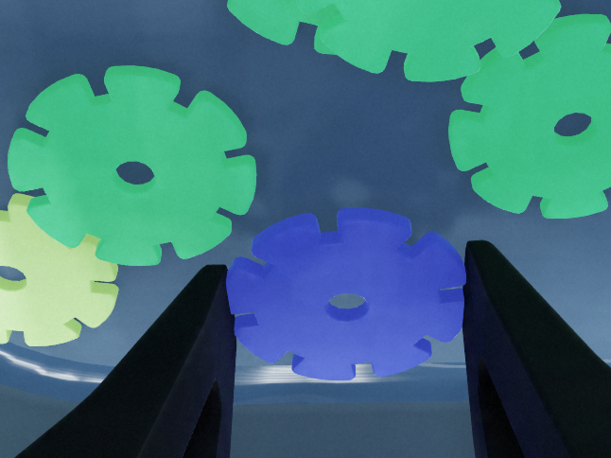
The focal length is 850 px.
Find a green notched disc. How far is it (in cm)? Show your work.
Position in the image: (32, 162)
Edge pixels: (26, 113), (217, 209)
Size in pixels = sqrt((217 - 26)^2 + (209 - 113)^2) = 214 px
Actual size: about 2.8 cm
Depth = focal length * actual size / size in pixels = 850 * 2.8 / 214 = 11.1 cm
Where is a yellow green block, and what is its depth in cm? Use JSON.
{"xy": [51, 287], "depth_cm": 13.0}
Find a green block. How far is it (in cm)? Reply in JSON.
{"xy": [519, 154], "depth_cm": 11.5}
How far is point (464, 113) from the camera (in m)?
0.112
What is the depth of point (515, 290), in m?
0.092
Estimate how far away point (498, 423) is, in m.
0.098
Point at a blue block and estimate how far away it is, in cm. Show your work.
Position in the image: (290, 284)
Edge pixels: (226, 294), (463, 294)
Size in pixels = 463 - 226 = 237 px
Actual size: about 3.1 cm
Depth = focal length * actual size / size in pixels = 850 * 3.1 / 237 = 11.1 cm
